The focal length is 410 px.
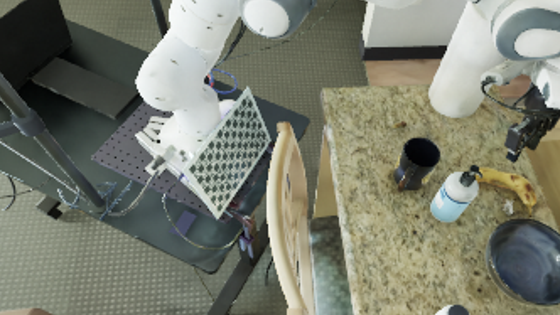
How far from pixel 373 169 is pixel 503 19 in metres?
0.437

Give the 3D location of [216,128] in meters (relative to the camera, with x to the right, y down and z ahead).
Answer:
(-0.152, -0.064, 1.046)

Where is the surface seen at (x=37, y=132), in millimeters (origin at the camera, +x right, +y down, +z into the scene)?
(-484, -43, 885)

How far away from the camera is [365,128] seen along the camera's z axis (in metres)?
1.038

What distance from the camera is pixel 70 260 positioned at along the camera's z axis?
1.866 m

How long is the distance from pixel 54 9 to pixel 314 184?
4.118 feet

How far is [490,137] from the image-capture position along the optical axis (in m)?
1.020

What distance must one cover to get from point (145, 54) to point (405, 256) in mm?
1145

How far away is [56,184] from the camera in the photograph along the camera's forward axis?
121.4 cm

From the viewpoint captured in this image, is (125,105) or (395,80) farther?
(395,80)

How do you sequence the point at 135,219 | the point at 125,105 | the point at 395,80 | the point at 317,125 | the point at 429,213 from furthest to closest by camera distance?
the point at 395,80 > the point at 317,125 > the point at 125,105 > the point at 135,219 > the point at 429,213

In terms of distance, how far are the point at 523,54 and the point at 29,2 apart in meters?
1.309

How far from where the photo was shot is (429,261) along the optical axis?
0.827m

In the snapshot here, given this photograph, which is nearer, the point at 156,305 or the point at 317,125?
the point at 156,305

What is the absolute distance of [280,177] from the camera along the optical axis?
87.0 centimetres

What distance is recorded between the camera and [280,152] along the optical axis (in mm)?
907

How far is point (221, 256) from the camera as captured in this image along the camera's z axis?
107.8 centimetres
